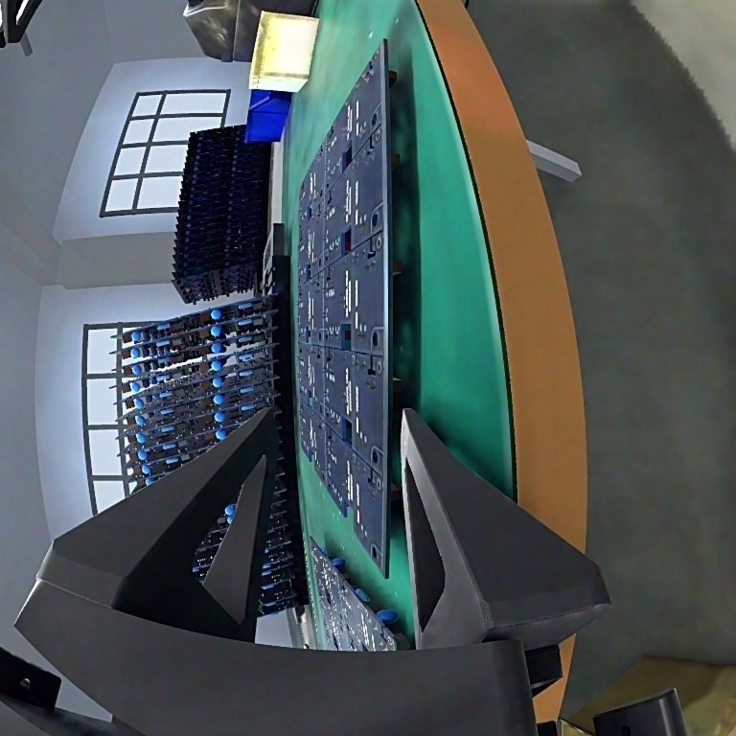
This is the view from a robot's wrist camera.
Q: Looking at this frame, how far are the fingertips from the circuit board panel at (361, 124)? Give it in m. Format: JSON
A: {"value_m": 0.114}
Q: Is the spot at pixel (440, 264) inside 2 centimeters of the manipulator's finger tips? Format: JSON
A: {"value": false}
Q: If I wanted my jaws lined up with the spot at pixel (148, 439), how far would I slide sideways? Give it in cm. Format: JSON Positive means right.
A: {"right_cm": -22.0}
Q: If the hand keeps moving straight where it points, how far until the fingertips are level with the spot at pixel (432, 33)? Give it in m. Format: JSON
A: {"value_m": 0.059}
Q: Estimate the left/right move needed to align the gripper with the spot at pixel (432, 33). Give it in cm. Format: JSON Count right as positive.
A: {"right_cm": 3.2}
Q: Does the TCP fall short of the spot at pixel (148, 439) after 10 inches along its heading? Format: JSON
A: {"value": false}
